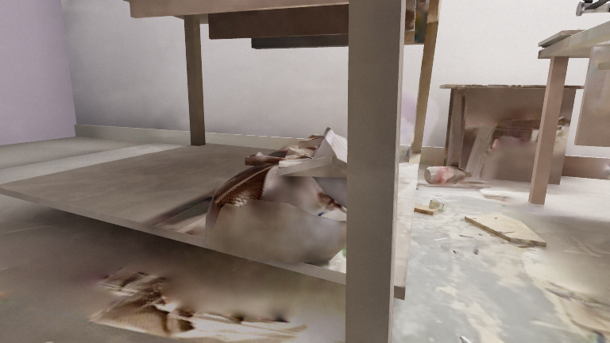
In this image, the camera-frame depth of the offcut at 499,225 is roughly 99 cm.
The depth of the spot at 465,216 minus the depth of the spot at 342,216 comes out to 55 cm.
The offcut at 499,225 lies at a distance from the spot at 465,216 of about 9 cm.
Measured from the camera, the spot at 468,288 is 69 cm away.
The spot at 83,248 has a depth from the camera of 84 cm.
